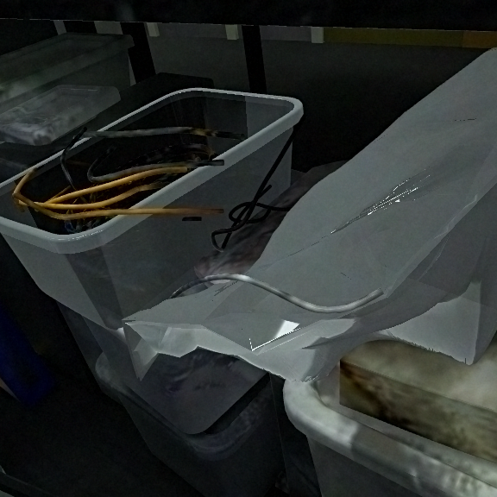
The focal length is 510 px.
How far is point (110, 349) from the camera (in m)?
0.747
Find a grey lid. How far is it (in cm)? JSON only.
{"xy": [66, 106], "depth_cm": 83.9}
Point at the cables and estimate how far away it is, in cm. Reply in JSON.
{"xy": [105, 214], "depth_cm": 49.5}
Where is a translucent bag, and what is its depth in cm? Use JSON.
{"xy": [490, 158], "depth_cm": 19.5}
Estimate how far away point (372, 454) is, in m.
0.426
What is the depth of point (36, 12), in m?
0.434
